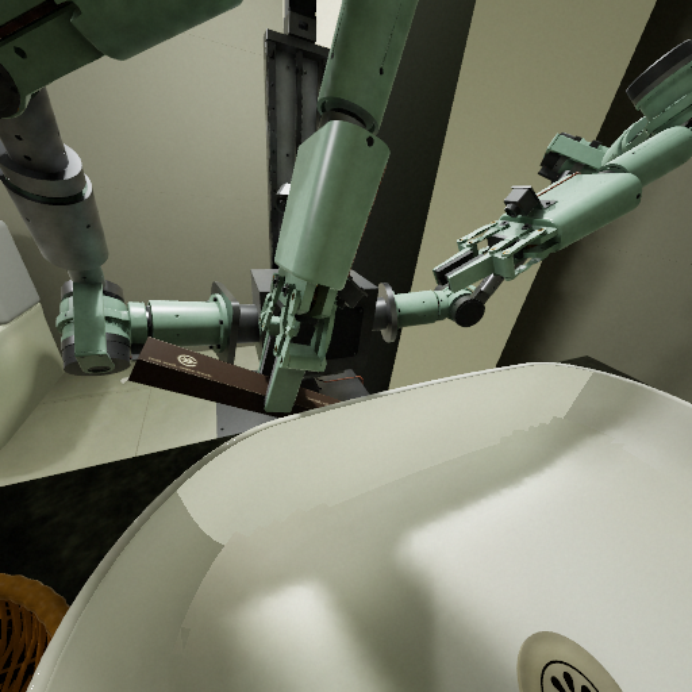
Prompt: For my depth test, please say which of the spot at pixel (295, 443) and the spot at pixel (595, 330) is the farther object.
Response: the spot at pixel (595, 330)

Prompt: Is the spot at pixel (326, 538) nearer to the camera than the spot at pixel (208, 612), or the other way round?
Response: the spot at pixel (208, 612)

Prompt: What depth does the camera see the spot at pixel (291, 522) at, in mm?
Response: about 201 mm

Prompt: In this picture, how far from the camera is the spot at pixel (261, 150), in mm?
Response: about 1451 mm

